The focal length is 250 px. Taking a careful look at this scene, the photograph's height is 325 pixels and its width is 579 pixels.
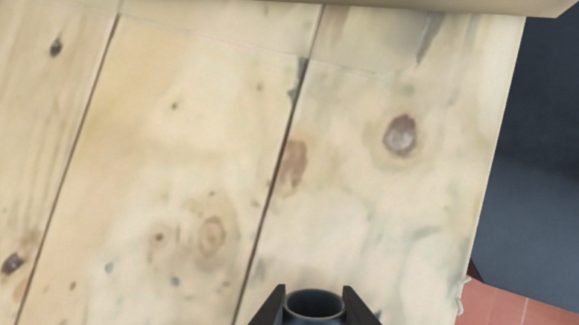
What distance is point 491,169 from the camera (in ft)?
1.442

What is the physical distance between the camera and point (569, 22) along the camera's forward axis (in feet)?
1.510

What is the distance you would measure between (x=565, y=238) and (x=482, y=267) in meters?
0.160

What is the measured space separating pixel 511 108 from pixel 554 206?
0.194 meters

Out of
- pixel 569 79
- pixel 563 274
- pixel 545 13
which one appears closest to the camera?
pixel 545 13

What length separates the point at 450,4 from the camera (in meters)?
0.120

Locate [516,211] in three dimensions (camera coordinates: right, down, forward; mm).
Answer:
(419, 93, 426)

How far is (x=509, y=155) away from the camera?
440 mm

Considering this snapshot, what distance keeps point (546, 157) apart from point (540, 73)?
160 mm

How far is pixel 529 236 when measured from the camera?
41.8 cm

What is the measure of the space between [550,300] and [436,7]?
1.911 feet

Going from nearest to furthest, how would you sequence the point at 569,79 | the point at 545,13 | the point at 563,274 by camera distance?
the point at 545,13 < the point at 563,274 < the point at 569,79

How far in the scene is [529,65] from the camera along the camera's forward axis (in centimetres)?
45.7

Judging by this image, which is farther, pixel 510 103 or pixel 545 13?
pixel 510 103

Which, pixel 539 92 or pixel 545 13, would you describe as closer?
pixel 545 13

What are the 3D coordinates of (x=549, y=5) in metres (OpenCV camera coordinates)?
(0.121, -0.072, 0.113)

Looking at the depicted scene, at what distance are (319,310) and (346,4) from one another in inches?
5.68

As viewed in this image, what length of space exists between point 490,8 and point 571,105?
54.1 centimetres

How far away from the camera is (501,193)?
432 mm

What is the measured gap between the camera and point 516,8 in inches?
4.59

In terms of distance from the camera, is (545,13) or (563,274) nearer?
(545,13)

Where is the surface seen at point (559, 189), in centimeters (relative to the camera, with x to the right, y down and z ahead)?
(49.8, 5.2, 42.4)

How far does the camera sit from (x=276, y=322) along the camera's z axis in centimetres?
7.4
